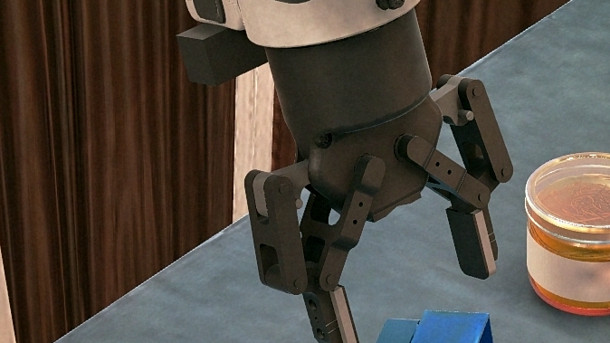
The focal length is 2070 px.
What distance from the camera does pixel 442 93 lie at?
3.428 feet

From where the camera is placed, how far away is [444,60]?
82.24 inches

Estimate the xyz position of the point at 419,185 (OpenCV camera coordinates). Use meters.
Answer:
(0.057, 0.007, 1.033)

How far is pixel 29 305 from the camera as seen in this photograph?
1.65 meters

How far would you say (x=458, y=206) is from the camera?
1066mm

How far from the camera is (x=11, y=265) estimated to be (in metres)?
1.59

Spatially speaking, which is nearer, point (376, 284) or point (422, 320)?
point (422, 320)

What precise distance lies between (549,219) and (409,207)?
15.4cm

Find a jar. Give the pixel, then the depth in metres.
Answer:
(593, 286), 1.224 metres

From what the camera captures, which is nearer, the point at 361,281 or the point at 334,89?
the point at 334,89

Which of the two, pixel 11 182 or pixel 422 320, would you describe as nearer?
pixel 422 320

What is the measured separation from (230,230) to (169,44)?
1.735 ft

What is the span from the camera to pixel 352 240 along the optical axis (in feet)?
3.30

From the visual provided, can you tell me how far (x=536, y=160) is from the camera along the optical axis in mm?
1386

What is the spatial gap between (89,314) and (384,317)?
23.41 inches

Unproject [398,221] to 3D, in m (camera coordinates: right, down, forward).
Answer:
(0.060, 0.032, 1.334)

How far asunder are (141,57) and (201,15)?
748 millimetres

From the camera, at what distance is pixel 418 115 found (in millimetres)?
1026
